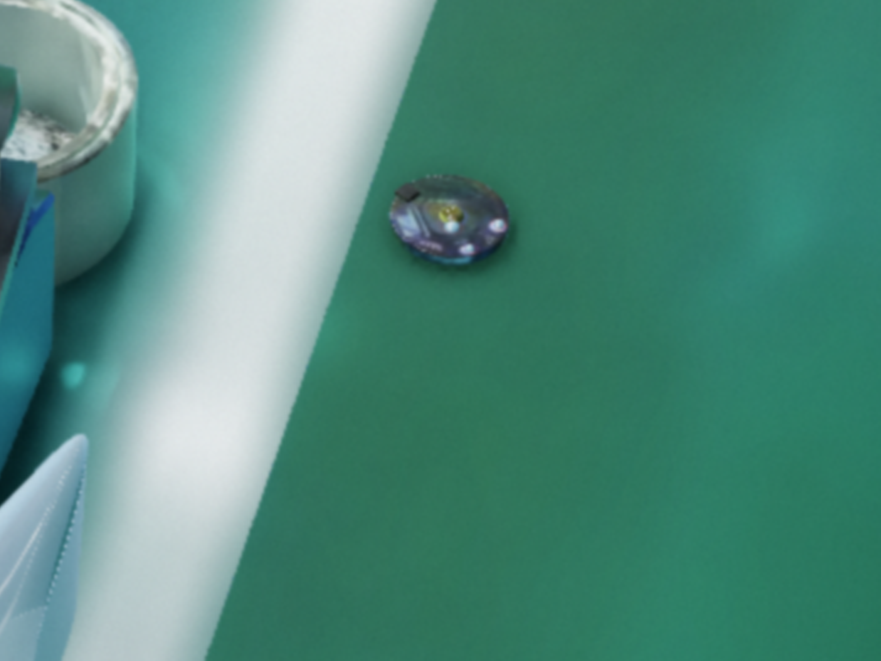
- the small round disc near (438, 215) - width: 0.04 m
